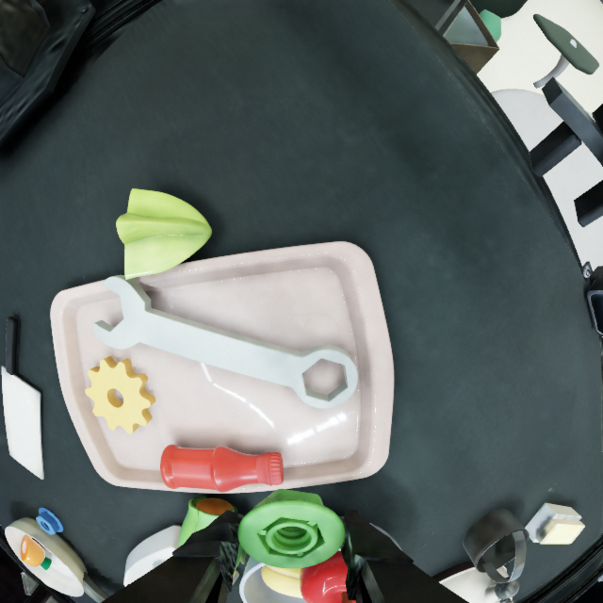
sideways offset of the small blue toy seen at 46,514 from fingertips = left: 26.0 centimetres
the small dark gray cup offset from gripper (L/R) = right: 19.2 centimetres
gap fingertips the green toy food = 15.5 centimetres
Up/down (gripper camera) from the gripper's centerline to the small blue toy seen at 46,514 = down
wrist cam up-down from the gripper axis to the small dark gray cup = down: 16.6 centimetres
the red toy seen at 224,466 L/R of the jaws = left
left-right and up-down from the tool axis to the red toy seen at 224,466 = left: 4.1 centimetres, then down: 2.4 centimetres
